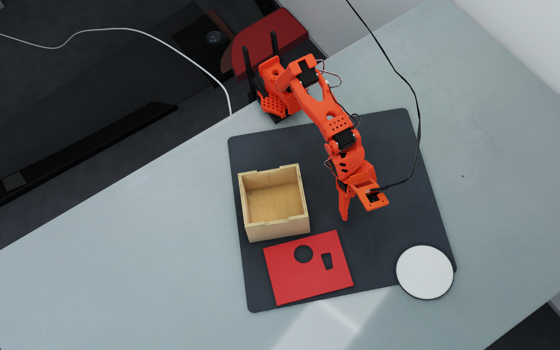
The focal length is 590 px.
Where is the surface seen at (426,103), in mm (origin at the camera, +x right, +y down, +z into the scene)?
(323, -158, 1300)

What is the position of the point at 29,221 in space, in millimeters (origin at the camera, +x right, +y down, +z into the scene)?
(-889, 166, 2086)

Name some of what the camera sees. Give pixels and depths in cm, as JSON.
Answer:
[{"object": "red flat plate", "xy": [289, 274], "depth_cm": 113.3}, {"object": "wooden box", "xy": [270, 197], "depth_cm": 121.1}]

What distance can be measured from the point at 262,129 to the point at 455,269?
50.0 centimetres

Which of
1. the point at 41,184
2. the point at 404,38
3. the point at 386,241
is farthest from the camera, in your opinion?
the point at 41,184

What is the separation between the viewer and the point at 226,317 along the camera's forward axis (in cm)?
110.9

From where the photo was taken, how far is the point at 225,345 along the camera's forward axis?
108.4 cm

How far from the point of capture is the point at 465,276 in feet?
3.64

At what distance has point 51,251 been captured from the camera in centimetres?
120.1

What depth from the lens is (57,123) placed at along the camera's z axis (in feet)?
7.46

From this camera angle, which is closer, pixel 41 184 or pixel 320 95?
pixel 320 95

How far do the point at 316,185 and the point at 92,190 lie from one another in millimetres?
1177

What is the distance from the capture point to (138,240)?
1.20 m

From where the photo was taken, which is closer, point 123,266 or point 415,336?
point 415,336

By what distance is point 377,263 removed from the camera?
1133 millimetres

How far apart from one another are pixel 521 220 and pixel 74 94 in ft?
5.89

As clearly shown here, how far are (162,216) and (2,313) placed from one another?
356mm

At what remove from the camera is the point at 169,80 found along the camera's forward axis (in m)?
2.33
